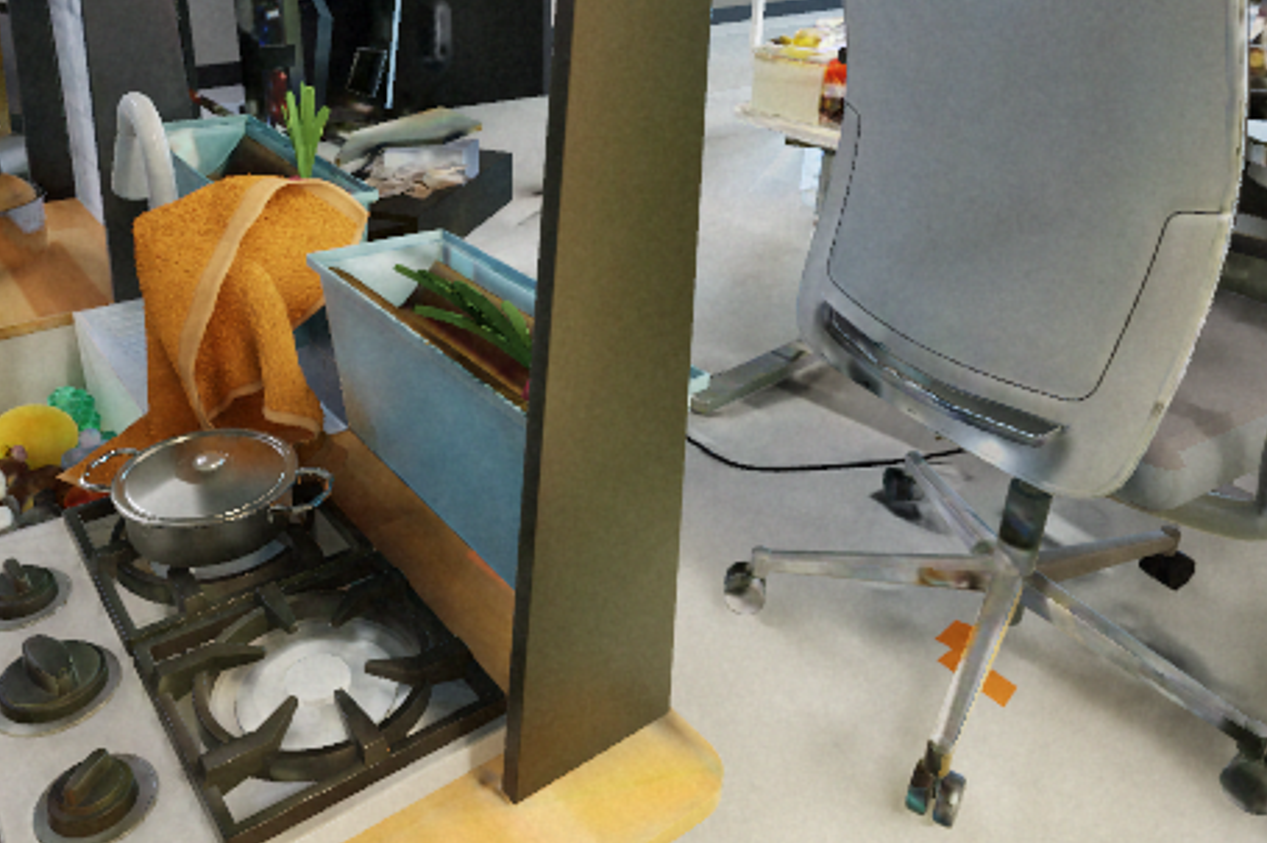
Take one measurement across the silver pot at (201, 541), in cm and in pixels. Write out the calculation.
Physical size ≈ 10.2 cm
Opposite edges: (136, 549), (322, 499)
Apparent size = sqrt((322 - 136)^2 + (549 - 499)^2) = 193 px
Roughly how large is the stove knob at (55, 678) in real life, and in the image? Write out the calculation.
Physical size ≈ 5.0 cm
Opposite edges: (0, 678), (108, 678)
Apparent size = 108 - 0 = 108 px
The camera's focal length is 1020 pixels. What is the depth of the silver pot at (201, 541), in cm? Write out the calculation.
Depth = focal length * physical size / apparent size = 1020 * 10.2 / 193 = 53.9 cm
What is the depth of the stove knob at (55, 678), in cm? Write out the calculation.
Depth = focal length * physical size / apparent size = 1020 * 5.0 / 108 = 47.2 cm
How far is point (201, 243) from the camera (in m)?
0.66
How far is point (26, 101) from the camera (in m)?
1.16
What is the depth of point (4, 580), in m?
0.55
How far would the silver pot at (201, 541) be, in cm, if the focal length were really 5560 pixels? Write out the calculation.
Depth = focal length * physical size / apparent size = 5560 * 10.2 / 193 = 293.8 cm
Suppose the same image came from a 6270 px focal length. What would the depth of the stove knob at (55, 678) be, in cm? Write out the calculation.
Depth = focal length * physical size / apparent size = 6270 * 5.0 / 108 = 290.3 cm
